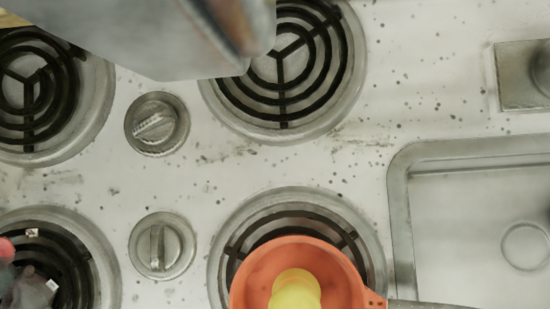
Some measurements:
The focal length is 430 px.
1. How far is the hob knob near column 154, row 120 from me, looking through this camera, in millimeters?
I'd say 319 mm.
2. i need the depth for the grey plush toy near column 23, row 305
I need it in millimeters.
Its depth is about 306 mm.
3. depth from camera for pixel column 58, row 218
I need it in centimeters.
Close to 32.9 cm.
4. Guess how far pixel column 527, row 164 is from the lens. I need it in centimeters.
Looks like 37.9 cm.
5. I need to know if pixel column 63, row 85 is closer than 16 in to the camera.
Yes
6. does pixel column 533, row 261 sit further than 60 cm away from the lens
No
